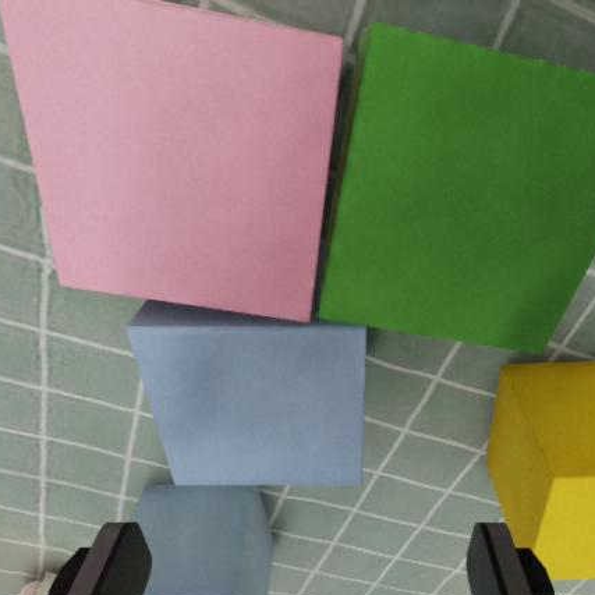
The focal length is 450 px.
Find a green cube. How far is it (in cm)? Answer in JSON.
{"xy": [513, 141], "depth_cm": 10.2}
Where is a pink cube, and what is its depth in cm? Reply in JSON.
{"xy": [177, 197], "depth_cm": 10.9}
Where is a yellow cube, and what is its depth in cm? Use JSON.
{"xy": [585, 502], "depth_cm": 17.3}
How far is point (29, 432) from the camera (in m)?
0.251
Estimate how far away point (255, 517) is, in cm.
26.4
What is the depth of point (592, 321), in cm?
21.1
